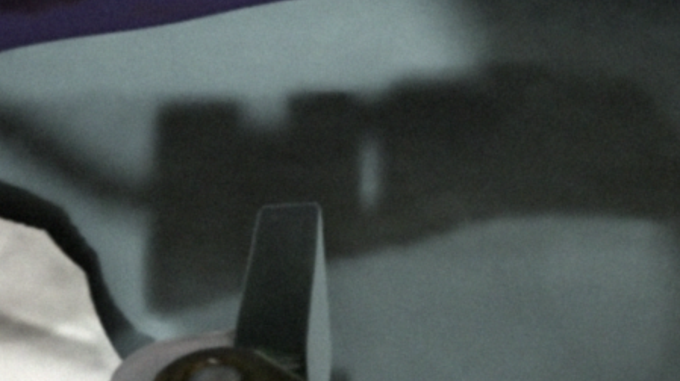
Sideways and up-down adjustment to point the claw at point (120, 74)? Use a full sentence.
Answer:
Before approaching point (120, 74), the arm must first move 7.9 cm left and 0.6 cm up.
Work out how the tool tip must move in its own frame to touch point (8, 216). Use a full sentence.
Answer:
In the gripper's frame, the offset from the fingertips to point (8, 216) is 9.6 cm left, 1.4 cm down and 3.4 cm forward.
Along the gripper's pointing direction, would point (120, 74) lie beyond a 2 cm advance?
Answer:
Yes
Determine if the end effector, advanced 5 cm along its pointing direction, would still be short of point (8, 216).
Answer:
No
